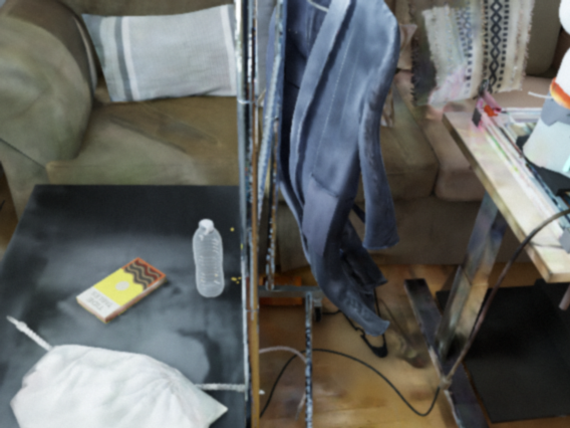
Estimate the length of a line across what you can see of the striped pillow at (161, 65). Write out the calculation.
Physical size: about 27.1 cm
Edges: (158, 16), (164, 98)
Size in pixels = sqrt((164 - 158)^2 + (98 - 16)^2) = 82 px
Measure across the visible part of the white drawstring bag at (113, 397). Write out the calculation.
Physical size: about 38.0 cm
Edges: (22, 387), (226, 410)
Size in pixels = sqrt((226 - 22)^2 + (410 - 387)^2) = 205 px
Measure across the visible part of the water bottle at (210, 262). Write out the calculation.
Physical size: about 5.7 cm
Edges: (195, 263), (222, 262)
Size in pixels = sqrt((222 - 195)^2 + (263 - 262)^2) = 27 px
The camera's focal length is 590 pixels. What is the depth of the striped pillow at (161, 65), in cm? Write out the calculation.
Depth = focal length * physical size / size in pixels = 590 * 27.1 / 82 = 195.0 cm
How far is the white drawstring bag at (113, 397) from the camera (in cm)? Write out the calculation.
Depth = focal length * physical size / size in pixels = 590 * 38.0 / 205 = 109.4 cm
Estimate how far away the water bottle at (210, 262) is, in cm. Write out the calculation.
Depth = focal length * physical size / size in pixels = 590 * 5.7 / 27 = 124.6 cm
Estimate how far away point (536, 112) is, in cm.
153.3
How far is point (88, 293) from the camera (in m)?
1.289
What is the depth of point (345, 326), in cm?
191.7
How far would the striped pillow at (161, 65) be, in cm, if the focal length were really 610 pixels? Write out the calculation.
Depth = focal length * physical size / size in pixels = 610 * 27.1 / 82 = 201.6 cm
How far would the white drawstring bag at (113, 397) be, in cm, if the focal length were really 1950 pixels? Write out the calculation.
Depth = focal length * physical size / size in pixels = 1950 * 38.0 / 205 = 361.5 cm
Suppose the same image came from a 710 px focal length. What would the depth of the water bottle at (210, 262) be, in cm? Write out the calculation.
Depth = focal length * physical size / size in pixels = 710 * 5.7 / 27 = 149.9 cm
